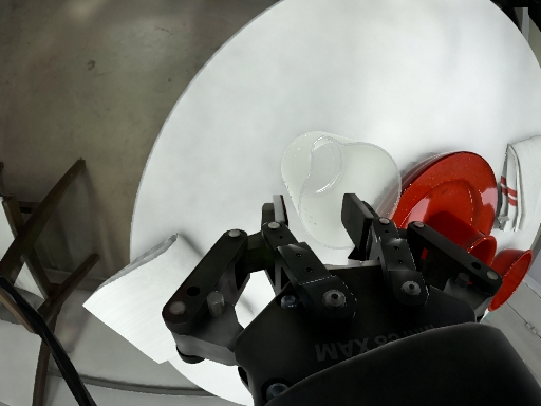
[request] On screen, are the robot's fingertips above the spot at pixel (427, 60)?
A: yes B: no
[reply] B: no
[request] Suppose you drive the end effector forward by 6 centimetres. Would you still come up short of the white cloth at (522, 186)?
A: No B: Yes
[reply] B: Yes
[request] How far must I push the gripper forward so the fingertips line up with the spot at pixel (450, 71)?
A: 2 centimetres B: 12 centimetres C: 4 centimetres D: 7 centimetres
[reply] B: 12 centimetres
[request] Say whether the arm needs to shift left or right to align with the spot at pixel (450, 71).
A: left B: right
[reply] B: right
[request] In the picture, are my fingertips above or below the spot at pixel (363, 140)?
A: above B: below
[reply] B: below
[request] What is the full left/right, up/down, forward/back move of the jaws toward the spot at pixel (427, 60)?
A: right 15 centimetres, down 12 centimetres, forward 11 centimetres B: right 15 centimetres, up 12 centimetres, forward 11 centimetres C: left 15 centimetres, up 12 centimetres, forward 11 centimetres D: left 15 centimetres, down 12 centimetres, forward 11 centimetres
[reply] B: right 15 centimetres, up 12 centimetres, forward 11 centimetres
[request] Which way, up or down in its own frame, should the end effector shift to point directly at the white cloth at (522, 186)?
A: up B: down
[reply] B: down
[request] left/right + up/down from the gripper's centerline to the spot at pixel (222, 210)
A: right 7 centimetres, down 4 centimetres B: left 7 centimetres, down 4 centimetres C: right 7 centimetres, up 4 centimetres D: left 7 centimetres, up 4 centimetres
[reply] B: left 7 centimetres, down 4 centimetres
